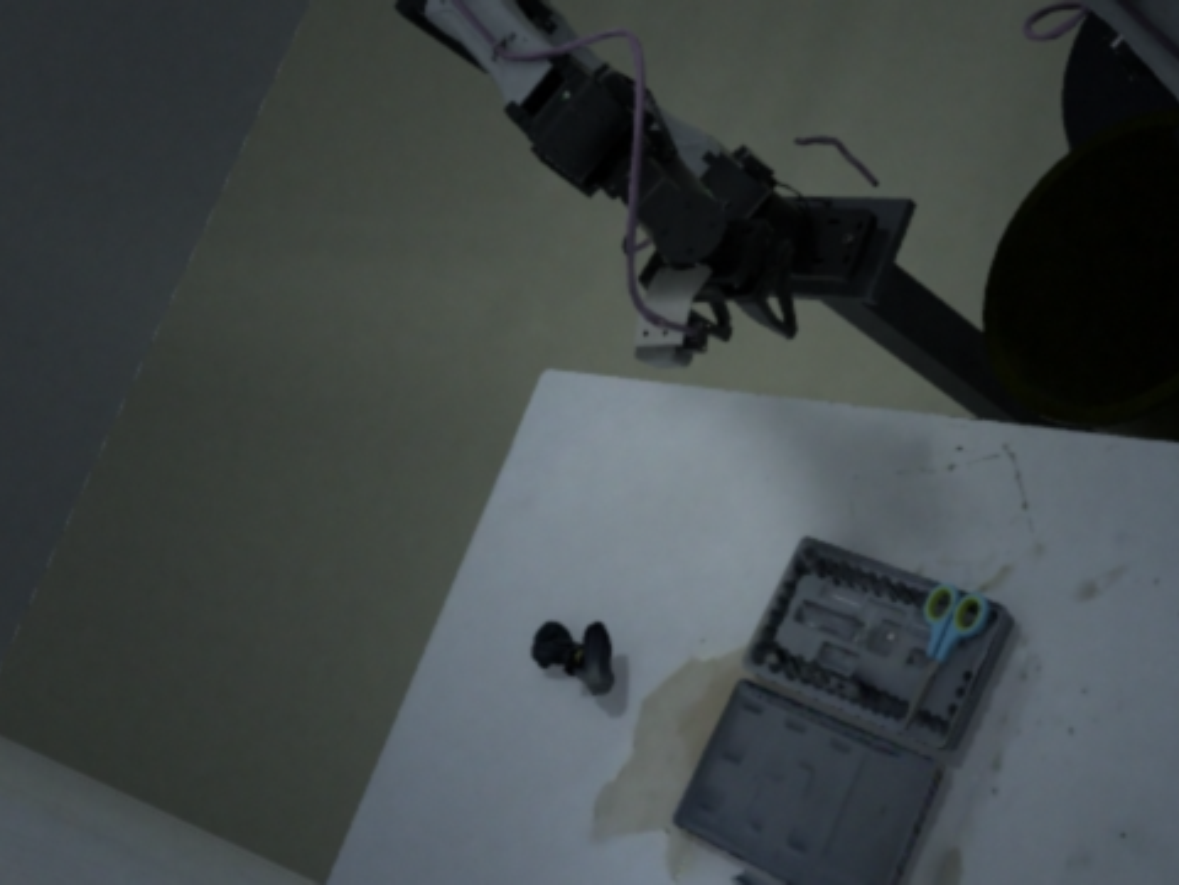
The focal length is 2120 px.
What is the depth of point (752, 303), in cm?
165.3
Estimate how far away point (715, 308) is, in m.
1.756
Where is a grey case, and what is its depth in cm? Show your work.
Position in the image: (762, 780)
Edges: (774, 877), (840, 718)
Size in pixels = sqrt((840 - 774)**2 + (877 - 718)**2) = 172 px
True size ~ 13.9 cm
Depth = focal length * true size / size in pixels = 2120 * 13.9 / 172 = 171.3 cm
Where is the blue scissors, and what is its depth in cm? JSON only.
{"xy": [941, 642], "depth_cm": 167.9}
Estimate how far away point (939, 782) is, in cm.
164.8
